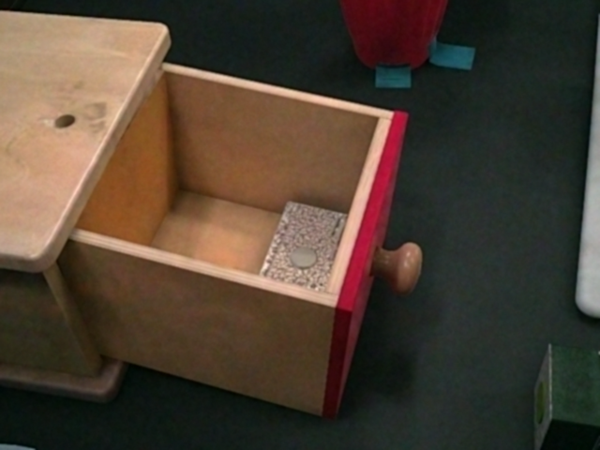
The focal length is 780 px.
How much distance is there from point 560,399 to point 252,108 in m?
0.187

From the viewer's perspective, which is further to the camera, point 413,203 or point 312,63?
point 312,63

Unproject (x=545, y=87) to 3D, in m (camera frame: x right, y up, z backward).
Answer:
(0.156, 0.087, -0.495)

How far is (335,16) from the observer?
0.560 metres

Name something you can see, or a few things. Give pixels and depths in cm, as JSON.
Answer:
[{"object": "red container", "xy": [401, 41], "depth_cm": 48.7}]

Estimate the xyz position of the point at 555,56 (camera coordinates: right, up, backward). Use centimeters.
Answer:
(16.9, 11.2, -51.5)

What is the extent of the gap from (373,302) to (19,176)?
180 mm

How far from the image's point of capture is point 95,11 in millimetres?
582

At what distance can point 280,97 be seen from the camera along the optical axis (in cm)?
35.8

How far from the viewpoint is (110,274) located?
0.310 metres

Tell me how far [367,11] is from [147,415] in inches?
10.60

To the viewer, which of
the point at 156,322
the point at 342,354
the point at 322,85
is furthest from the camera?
the point at 322,85

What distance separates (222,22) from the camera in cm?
56.3

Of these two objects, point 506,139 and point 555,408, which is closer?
point 555,408

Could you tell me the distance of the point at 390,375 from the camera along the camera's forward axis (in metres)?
0.364

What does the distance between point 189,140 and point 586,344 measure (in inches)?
8.61

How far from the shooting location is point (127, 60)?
1.164 ft

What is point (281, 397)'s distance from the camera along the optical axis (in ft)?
1.140
